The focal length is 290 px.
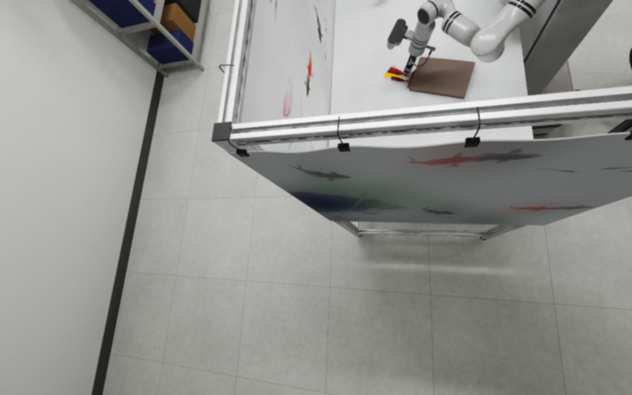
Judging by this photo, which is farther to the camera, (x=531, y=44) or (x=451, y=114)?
(x=531, y=44)

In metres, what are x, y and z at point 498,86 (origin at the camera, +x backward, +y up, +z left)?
(-1.110, 0.426, -0.697)

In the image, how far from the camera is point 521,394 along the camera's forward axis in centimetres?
145.9

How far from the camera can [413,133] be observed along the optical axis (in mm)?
429

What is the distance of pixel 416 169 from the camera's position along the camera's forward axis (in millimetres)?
541

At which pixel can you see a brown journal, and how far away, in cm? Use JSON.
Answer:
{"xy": [442, 76], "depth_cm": 116.3}

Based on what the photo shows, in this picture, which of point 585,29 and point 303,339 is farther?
point 303,339

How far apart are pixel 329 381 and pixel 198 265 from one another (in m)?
1.207

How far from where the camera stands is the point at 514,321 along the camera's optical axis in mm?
1537

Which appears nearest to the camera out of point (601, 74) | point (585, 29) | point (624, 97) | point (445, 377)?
point (624, 97)

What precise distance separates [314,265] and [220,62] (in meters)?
1.977

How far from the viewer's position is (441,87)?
115.7cm

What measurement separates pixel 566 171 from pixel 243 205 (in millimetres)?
1942

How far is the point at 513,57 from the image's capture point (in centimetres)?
111.9

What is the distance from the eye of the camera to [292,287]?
192.2 centimetres

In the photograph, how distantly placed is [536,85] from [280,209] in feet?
5.231

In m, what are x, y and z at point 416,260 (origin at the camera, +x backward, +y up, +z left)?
(-1.744, -0.376, -0.606)

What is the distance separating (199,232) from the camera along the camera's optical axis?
223.4 centimetres
